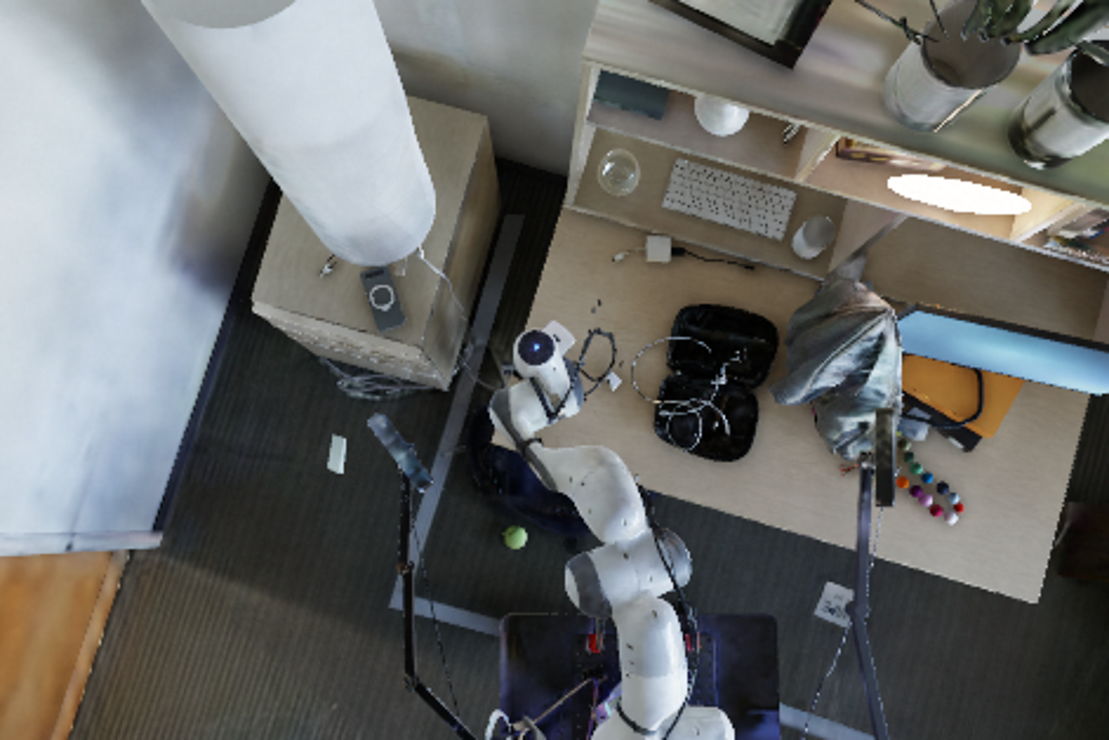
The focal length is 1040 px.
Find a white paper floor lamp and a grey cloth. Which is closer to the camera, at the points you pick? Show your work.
White paper floor lamp: at (286, 102), depth ≈ 142.5 cm
Grey cloth: at (822, 368), depth ≈ 197.2 cm
Depths: 142.5 < 197.2
Closer to the camera: white paper floor lamp
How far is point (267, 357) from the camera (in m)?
3.067
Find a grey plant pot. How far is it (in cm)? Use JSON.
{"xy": [940, 60], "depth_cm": 157.3}
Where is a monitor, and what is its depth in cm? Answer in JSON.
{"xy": [924, 328], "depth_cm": 191.0}
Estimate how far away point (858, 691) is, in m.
2.953
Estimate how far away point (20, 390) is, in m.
2.002
